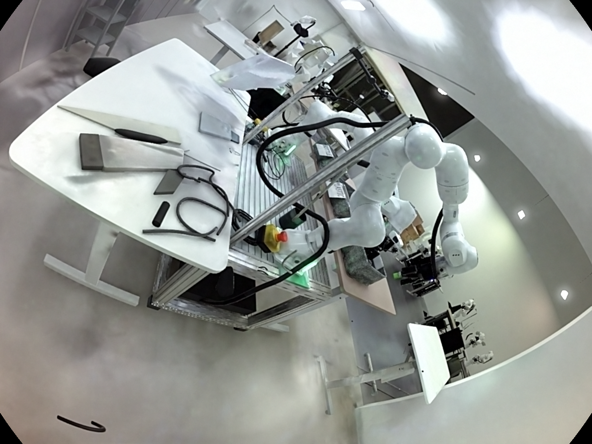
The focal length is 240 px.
**depth of the surface at (111, 306)
[cm] Roughly is fine. Write numbers in words.**
Ninety-one centimetres

**How far are the grey basket seen at (354, 269) and the emergency stop button seen at (269, 244) from each other? [cm] Roughly is fine. Write numbers in words.**
Forty centimetres

**For this photo, is the grey rectangular slab seen at (215, 127) or the black tapered rod seen at (123, 132) closer to the camera?**
The black tapered rod

**Please tell me whether the emergency stop button seen at (269, 244) or the pale pointed slab seen at (100, 120) is farther from the camera.**
The emergency stop button

**How far from the camera would you say the surface at (286, 432) is? [cm] Roughly is fine. Write numbers in words.**
One hundred twenty-two centimetres

**Tell me if the surface at (146, 193) is farther away than the surface at (169, 398). Write 1 for yes and 0 for no.**
0

**Depth estimate for the grey basket seen at (354, 269), please. [cm] Roughly is fine. Write numbers in words.**
One hundred centimetres

**What is the depth value of the white angular slab seen at (262, 66)? [cm] Roughly is fine. Write numbers in words.**
One hundred three centimetres

